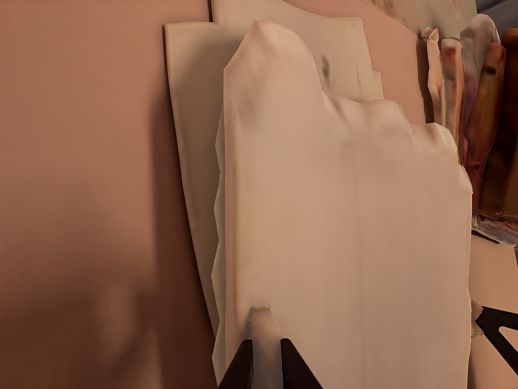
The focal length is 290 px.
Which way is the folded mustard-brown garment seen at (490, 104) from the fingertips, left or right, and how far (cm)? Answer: My estimate is 27.5 centimeters to the right.
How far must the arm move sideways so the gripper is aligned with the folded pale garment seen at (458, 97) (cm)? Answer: Around 25.0 centimeters to the right.
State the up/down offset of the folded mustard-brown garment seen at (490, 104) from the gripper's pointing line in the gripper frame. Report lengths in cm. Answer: A correction of 8.4 centimeters up.
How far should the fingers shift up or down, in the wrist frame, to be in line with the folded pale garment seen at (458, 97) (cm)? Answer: Shift 9.2 centimeters up to line up.
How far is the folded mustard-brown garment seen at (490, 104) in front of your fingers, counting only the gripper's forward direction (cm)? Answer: Around 27.7 centimeters to go.
